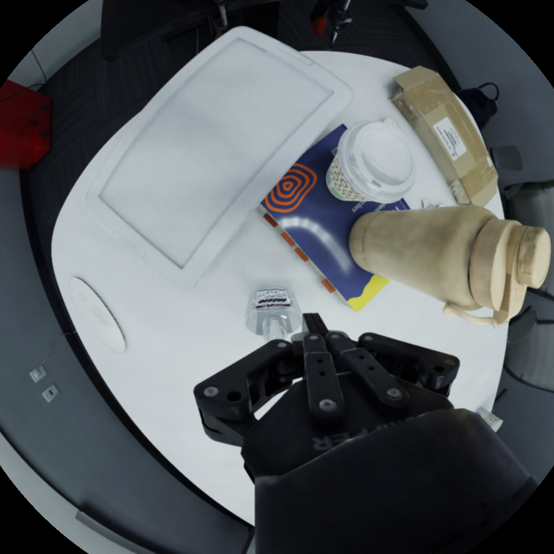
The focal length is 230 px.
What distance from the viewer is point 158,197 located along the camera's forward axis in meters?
0.233

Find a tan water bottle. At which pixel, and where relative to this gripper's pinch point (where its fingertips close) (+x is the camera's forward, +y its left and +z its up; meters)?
(386, 236), offset (0.054, -0.091, 0.079)

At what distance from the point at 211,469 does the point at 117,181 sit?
2.375ft

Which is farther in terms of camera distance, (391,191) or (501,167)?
(501,167)

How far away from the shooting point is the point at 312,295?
0.390 metres

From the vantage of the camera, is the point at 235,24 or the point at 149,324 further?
the point at 235,24

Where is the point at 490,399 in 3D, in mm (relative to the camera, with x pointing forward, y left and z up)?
(523, -824, -472)

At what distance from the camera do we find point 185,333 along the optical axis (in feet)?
1.287

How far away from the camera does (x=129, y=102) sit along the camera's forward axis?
873mm

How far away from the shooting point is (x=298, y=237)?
32.1 centimetres

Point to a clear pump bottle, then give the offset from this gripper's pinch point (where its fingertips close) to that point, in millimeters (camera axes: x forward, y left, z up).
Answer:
(280, 315), offset (108, 20, -11)

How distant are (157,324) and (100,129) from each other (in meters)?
1.371

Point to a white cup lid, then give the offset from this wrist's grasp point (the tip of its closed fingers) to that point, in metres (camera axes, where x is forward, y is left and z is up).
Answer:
(384,157), offset (0.015, -0.079, 0.151)

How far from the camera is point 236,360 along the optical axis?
408 millimetres

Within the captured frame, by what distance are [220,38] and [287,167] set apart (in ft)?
0.734

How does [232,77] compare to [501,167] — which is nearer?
[232,77]

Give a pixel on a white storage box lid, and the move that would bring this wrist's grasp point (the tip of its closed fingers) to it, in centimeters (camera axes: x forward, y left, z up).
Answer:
(259, 107), offset (4.9, 4.5, 23.4)

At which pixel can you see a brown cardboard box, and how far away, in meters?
[443,123], 0.281 meters

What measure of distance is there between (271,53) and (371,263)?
1.002 feet

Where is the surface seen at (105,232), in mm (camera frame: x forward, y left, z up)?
(345, 323, 83)

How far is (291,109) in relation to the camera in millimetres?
221

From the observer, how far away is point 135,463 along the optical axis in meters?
1.085
